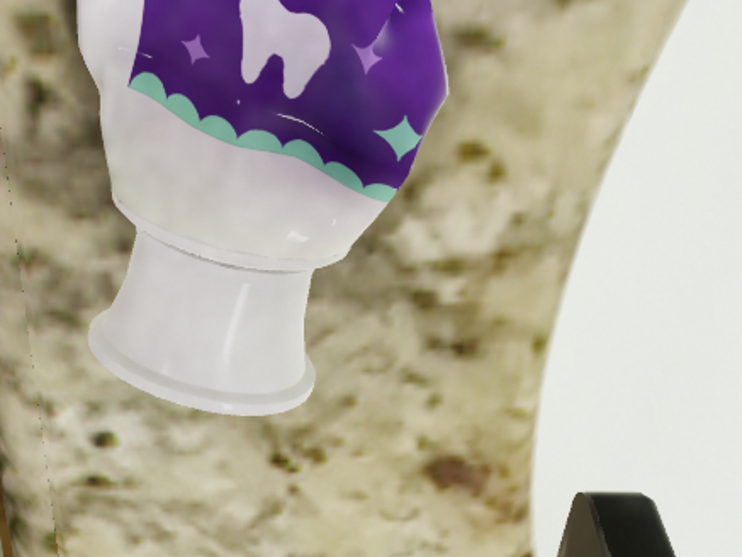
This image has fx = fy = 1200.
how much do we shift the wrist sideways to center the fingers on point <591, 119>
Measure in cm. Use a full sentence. Measured left/right from the fingertips, point <591, 119> sits 4.7 cm to the right.
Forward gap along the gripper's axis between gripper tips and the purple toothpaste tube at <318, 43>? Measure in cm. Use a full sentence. The purple toothpaste tube at <318, 43> lies ahead of the gripper tips, along the gripper axis, by 4.1 cm.
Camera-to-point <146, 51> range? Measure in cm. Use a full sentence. In this image, the depth of point <146, 51> is roughly 15.1 cm.
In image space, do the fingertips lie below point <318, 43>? Yes.
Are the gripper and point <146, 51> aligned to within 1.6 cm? No.
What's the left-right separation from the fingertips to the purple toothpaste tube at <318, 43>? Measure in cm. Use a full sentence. The horizontal offset in the image from the tool tip to the purple toothpaste tube at <318, 43> is 0.5 cm to the right.
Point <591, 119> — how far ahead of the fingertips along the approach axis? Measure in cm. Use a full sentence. Point <591, 119> lies ahead of the gripper tips, along the gripper axis, by 6.4 cm.
